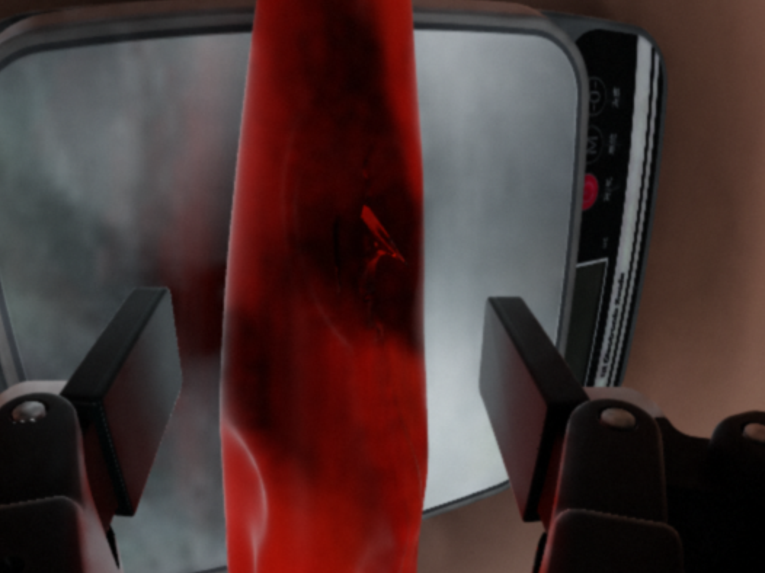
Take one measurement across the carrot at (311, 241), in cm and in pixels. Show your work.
Physical size ~ 3.3 cm
Edge pixels: (228, 243), (424, 240)
Size in pixels = sqrt((424 - 228)**2 + (243 - 240)**2) = 196 px
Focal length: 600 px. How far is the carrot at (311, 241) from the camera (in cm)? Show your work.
Distance = focal length * physical size / size in pixels = 600 * 3.3 / 196 = 10.1 cm
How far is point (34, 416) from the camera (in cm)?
6.4
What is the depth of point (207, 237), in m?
0.117
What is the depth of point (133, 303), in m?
0.100
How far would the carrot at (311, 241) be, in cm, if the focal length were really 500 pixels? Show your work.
Distance = focal length * physical size / size in pixels = 500 * 3.3 / 196 = 8.4 cm
